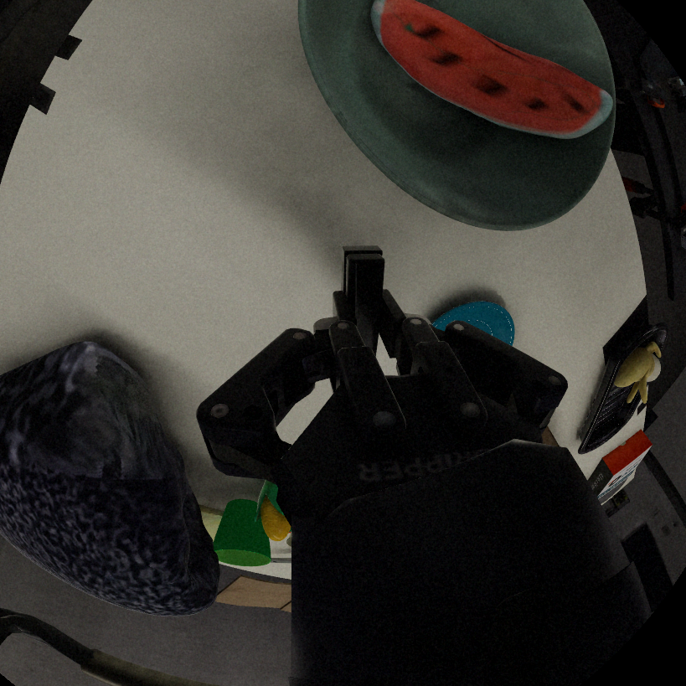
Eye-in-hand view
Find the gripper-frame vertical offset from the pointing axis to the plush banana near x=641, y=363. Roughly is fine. Down by 8 cm.
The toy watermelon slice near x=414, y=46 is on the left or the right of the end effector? Right.
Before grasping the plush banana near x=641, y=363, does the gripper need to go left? No.
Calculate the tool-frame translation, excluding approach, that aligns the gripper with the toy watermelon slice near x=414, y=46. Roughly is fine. Right by 2 cm, then up by 15 cm.
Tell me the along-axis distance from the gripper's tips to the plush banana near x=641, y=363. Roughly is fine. 2 cm.
